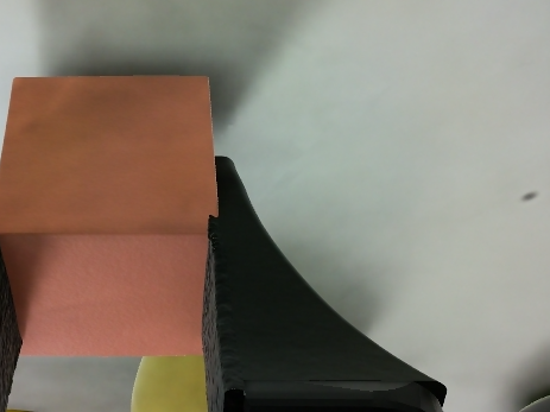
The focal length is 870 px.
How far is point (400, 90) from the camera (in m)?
0.166
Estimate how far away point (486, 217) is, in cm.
19.4
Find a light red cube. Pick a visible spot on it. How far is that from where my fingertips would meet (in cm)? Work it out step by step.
Where the fingertips would meet: at (114, 210), depth ~ 15.8 cm
Light red cube: at (106, 214), depth ~ 13.0 cm
Ahead = object depth - fingertip depth = 13.0 - 15.8 = -2.8 cm
Right of the fingertips ~ 0.1 cm
Down from the fingertips ~ -0.1 cm
Straight-line distance = sqrt(ahead**2 + right**2 + down**2) = sqrt((-2.8)**2 + 0.1**2 + (-0.1)**2) = 2.8 cm
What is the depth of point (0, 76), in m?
0.165
